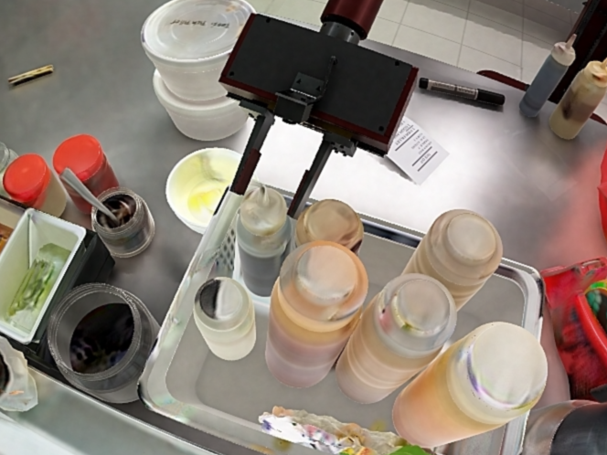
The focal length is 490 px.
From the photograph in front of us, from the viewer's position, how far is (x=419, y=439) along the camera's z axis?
1.403 ft

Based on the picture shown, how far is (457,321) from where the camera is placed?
0.543 meters

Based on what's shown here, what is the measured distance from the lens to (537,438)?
376 mm

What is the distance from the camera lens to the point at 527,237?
60.9 cm

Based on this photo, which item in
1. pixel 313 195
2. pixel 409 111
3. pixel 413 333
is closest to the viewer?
pixel 413 333

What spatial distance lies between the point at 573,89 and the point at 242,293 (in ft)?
1.894

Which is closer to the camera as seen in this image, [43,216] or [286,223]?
[286,223]

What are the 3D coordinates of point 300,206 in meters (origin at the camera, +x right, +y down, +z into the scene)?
(-0.003, -0.018, 0.410)

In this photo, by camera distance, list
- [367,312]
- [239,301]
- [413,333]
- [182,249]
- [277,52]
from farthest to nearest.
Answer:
[182,249]
[277,52]
[239,301]
[367,312]
[413,333]

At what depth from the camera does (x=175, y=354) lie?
1.449ft

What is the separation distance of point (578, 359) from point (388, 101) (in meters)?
0.375

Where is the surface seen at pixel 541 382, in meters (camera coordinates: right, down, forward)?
(0.162, 0.105, 0.293)

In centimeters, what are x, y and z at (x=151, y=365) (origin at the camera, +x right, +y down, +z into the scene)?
(-13.7, 12.4, 41.2)

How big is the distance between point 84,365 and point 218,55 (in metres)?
0.366

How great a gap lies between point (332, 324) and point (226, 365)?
8.49 inches

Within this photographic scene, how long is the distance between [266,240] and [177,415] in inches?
6.85

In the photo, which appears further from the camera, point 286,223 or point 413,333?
point 286,223

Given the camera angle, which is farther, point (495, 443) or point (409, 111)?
point (409, 111)

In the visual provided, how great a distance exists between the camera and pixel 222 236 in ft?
1.578

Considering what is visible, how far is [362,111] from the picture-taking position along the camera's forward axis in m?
0.392

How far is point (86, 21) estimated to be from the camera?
0.780 meters

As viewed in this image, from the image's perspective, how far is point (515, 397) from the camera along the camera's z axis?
0.943 ft

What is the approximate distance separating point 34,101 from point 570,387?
0.868 meters
